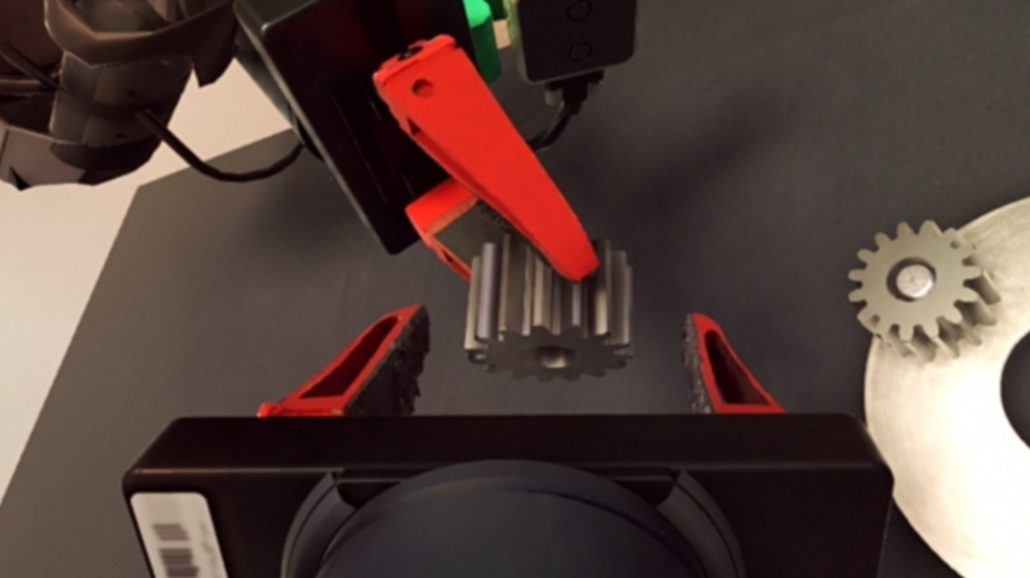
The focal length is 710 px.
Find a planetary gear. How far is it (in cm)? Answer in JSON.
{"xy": [906, 335], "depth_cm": 22.6}
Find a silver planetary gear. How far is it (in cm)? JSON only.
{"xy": [593, 322], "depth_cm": 16.8}
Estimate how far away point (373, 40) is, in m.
0.18
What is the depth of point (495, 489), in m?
0.09
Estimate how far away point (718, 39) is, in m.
0.38
